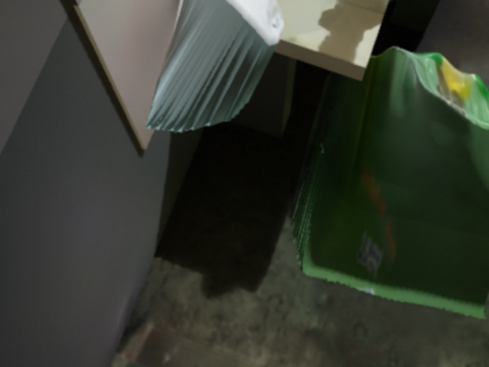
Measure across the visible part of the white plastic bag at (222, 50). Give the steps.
Real size ≈ 23.7 cm
Opposite edges: (172, 36), (267, 64)
Size in the image = √((267 − 172)² + (64 − 36)²) = 99 px
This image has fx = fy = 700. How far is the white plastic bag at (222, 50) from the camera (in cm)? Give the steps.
Distance = focal length × real size / size in the image = 700 × 23.7 / 99 = 167.6 cm
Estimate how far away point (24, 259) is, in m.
1.28
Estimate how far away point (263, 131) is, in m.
2.52
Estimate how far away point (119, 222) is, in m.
1.83
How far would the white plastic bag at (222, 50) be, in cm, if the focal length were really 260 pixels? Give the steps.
Distance = focal length × real size / size in the image = 260 × 23.7 / 99 = 62.2 cm
